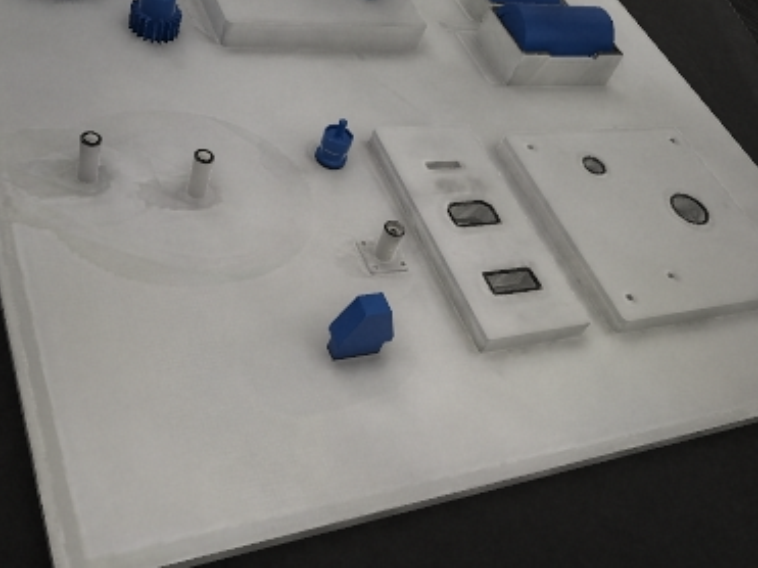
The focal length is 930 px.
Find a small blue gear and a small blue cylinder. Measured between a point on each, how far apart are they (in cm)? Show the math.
Small blue gear: pixel (160, 21), depth ≈ 40.4 cm
Small blue cylinder: pixel (334, 135), depth ≈ 38.5 cm
Gap across the image ≈ 9.3 cm
Depth gap = 40.4 - 38.5 = 1.9 cm
Total distance = √(gap across the image² + depth gap²) = √(9.3² + 1.9²) = 9.5 cm
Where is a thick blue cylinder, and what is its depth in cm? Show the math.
Pixel: (569, 23)
Edges: (554, 56), (556, 4)
Size in the image = √((556 - 554)² + (56 - 4)²) = 52 px
Physical size ≈ 2.7 cm
Distance = focal length × physical size / size in the image = 930 × 2.7 / 52 = 48.3 cm
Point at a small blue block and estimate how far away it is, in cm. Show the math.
Pixel: (362, 325)
Edges: (329, 330), (392, 320)
Size in the image = √((392 - 329)² + (330 - 320)²) = 64 px
Physical size ≈ 2.2 cm
Distance = focal length × physical size / size in the image = 930 × 2.2 / 64 = 32.0 cm
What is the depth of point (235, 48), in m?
0.426
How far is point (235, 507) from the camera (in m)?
0.279
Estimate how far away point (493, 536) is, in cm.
30.7
